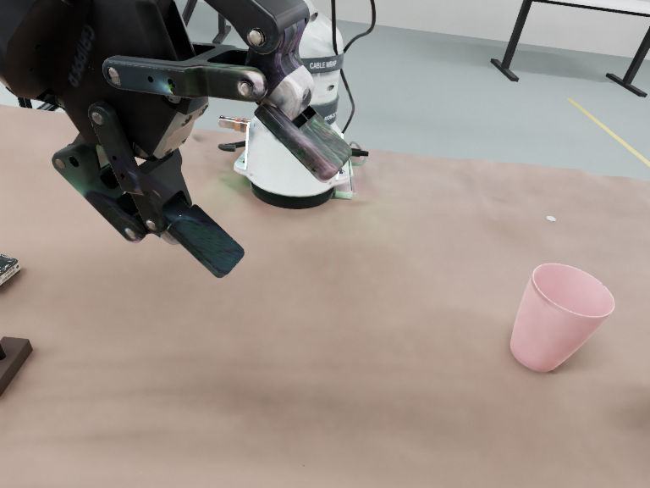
### Which is the closer of the two, the point at column 9, row 165 or the pink cup at column 550, row 305?
The pink cup at column 550, row 305

### If I'm looking through this camera, how far away is the point at column 68, row 394?
41.8 cm

### Less than 19 cm from the camera: is that where the point at column 38, row 373 is?
No

### Which would the camera see as farther away: the point at column 239, row 73 or the point at column 250, row 424?
The point at column 250, row 424

### Compute the depth of the point at column 285, row 168 in camera coordinates.
66.9 cm

### What is the depth value of the point at column 487, row 173?
89.2 cm

### Taking depth into account, what's the distance between the pink cup at column 550, row 305 and the point at column 38, row 373?
50.1 cm

